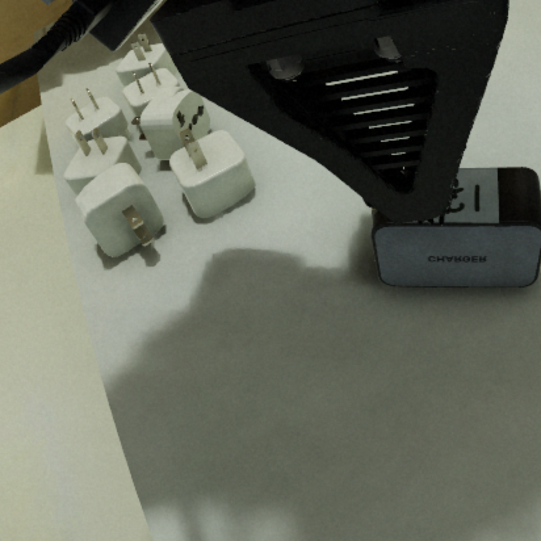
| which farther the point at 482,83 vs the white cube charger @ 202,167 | white cube charger @ 202,167 |
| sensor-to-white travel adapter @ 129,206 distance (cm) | 26.4 |
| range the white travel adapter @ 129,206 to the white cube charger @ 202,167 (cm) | 4.2 |
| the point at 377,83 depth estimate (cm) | 11.2 |
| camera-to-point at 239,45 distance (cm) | 9.5 |
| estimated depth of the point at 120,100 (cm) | 39.2 |
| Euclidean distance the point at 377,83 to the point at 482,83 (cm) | 2.6 |
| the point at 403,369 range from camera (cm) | 20.2 |
